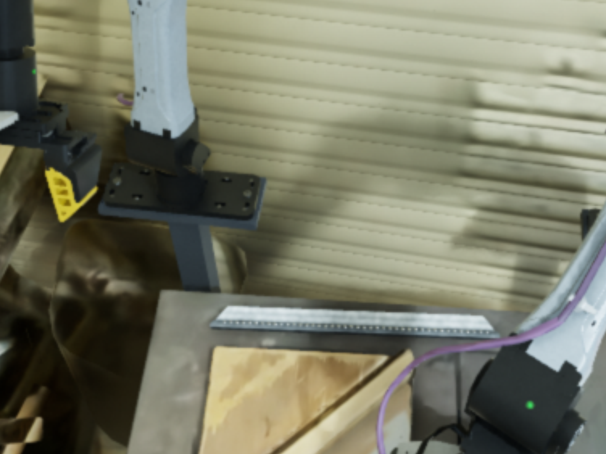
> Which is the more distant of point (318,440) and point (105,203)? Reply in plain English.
My answer is point (105,203).
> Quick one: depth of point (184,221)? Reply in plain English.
It's 1163 millimetres away.
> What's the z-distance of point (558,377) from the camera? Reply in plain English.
Somewhere near 692 millimetres.
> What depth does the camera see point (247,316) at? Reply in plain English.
1069 millimetres.
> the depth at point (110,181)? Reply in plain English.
Looks like 1184 millimetres.
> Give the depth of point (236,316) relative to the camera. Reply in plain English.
Its depth is about 1070 millimetres.
